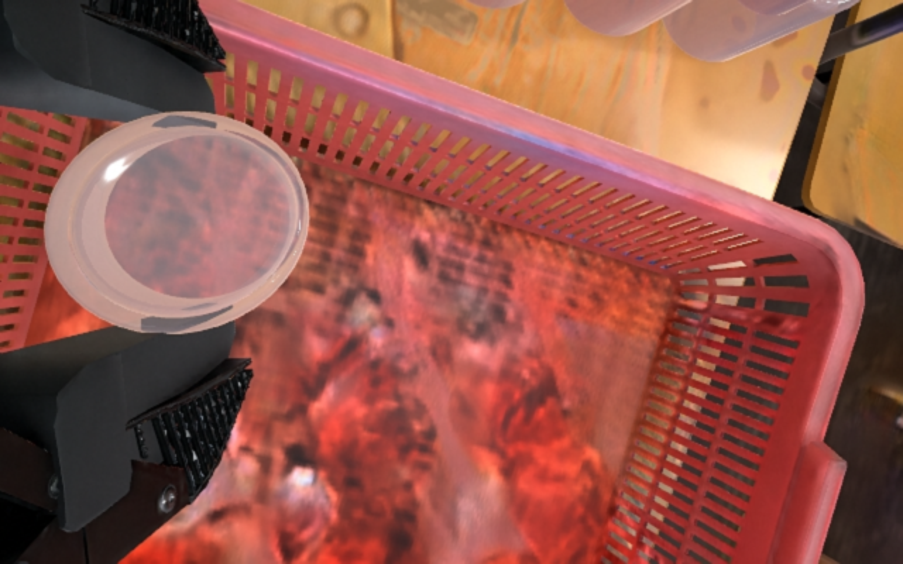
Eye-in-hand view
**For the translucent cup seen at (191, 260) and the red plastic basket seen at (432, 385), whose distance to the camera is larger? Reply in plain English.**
Comparing the red plastic basket seen at (432, 385) and the translucent cup seen at (191, 260), the more distant object is the red plastic basket.

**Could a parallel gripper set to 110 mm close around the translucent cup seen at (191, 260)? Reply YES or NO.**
YES

